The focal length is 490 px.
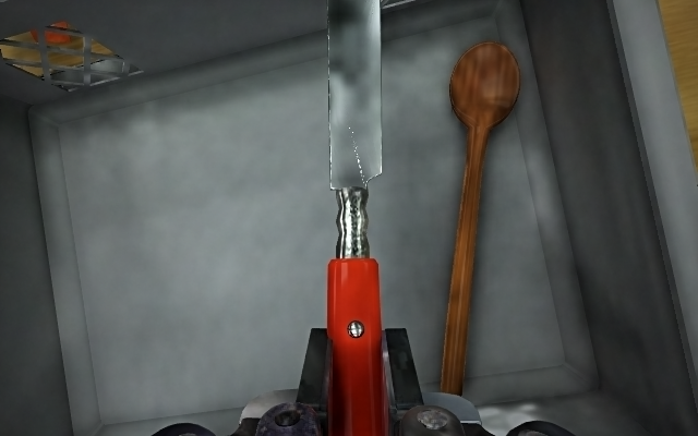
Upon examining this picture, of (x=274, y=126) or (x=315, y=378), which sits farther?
(x=274, y=126)

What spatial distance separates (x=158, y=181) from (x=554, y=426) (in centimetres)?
31.9

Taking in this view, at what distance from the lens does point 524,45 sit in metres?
0.30

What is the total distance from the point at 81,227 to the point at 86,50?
131 millimetres

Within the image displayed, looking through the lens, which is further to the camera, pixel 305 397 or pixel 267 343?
pixel 267 343

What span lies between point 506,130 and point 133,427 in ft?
1.07

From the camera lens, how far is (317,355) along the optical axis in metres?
0.12

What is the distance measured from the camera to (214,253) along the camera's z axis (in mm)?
340

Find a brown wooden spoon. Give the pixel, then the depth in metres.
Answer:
(481, 109), 0.304 metres

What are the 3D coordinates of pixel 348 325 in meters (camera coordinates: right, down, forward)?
(0.000, 0.028, 0.129)

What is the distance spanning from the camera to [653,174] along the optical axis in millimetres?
184

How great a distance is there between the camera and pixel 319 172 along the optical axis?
329mm

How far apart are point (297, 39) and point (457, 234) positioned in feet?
0.54

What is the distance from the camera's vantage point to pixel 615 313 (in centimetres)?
24.1

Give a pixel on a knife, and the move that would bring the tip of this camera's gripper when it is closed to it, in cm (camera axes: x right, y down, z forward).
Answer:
[351,124], offset (-0.1, -6.8, 0.3)

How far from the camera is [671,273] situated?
183 millimetres

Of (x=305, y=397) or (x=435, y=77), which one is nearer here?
(x=305, y=397)

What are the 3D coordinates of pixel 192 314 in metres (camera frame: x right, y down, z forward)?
(-0.110, 0.068, 0.342)

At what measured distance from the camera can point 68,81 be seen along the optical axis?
1.147 ft
